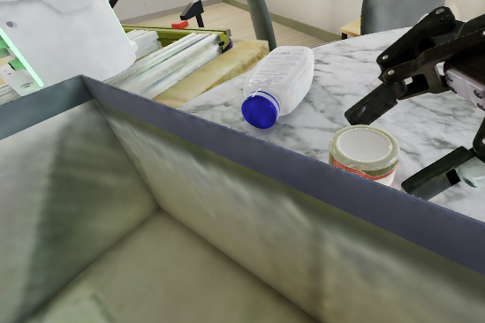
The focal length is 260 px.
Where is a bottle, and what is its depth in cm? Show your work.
Pixel: (295, 63)
Edges: (258, 63), (309, 89)
Size in pixels = √((309 − 258)² + (89 − 63)²) = 57 px
True size ≈ 6.9 cm
Depth = focal length × true size / size in pixels = 260 × 6.9 / 57 = 31.5 cm
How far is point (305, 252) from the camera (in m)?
0.104
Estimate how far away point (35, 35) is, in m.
0.320
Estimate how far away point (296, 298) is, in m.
0.142
